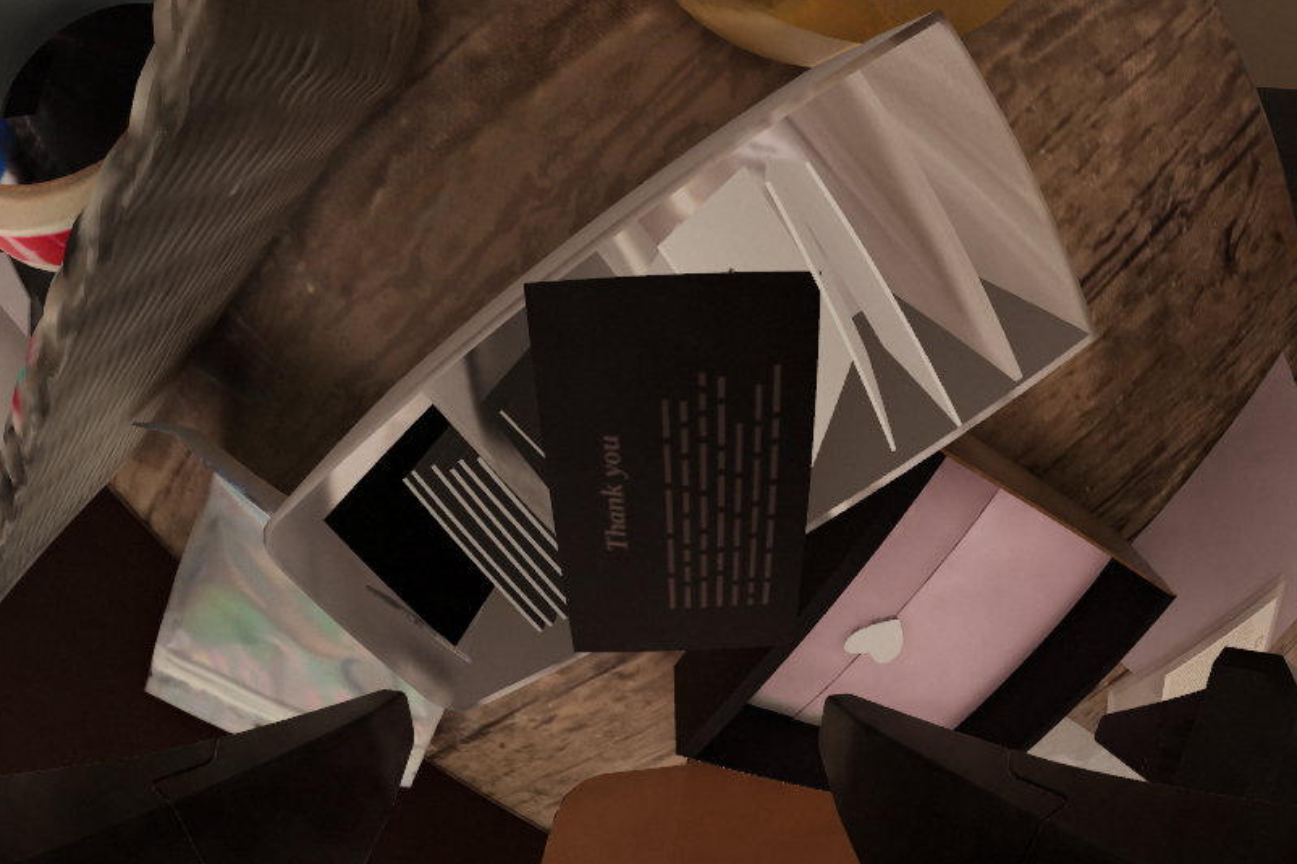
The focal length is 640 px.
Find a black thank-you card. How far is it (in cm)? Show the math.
Pixel: (670, 504)
Opposite edges: (546, 467), (811, 457)
Size in the image = √((811 − 546)² + (467 − 457)²) = 265 px
Real size ≈ 5.4 cm
Depth = focal length × real size / size in the image = 640 × 5.4 / 265 = 13.0 cm
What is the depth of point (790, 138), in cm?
17.7
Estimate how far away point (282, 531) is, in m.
0.148
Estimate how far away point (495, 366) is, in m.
0.158
